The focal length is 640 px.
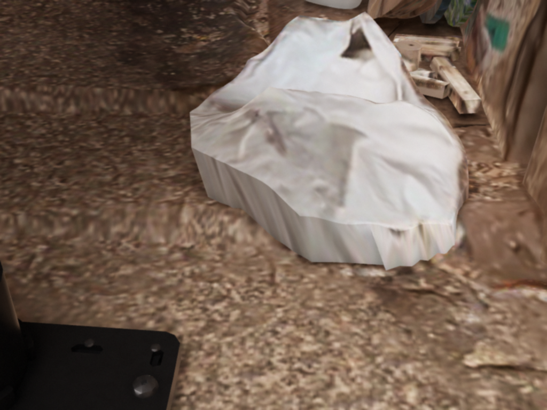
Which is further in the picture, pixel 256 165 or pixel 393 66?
pixel 393 66

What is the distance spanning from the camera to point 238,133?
1.282ft

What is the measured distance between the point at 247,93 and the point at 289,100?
0.08 metres

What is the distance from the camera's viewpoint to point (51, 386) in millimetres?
298

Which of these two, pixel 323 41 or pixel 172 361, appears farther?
pixel 323 41

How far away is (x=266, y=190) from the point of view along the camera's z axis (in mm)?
374

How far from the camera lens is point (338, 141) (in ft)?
1.29

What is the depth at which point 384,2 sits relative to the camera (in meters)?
0.63

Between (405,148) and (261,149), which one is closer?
(261,149)

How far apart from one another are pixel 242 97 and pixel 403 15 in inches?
10.08

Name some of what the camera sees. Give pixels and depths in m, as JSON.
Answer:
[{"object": "pale rectangular block", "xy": [456, 88], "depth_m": 0.538}]

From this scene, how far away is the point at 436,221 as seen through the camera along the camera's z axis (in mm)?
389

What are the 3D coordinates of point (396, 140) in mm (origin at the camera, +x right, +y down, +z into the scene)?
(77, -41, 403)

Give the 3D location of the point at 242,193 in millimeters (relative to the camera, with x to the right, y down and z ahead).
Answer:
(-19, -7, 396)

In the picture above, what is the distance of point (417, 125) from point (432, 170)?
30 millimetres

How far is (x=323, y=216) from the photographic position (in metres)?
0.37

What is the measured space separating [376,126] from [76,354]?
21.9 centimetres

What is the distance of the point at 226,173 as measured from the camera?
39.1cm
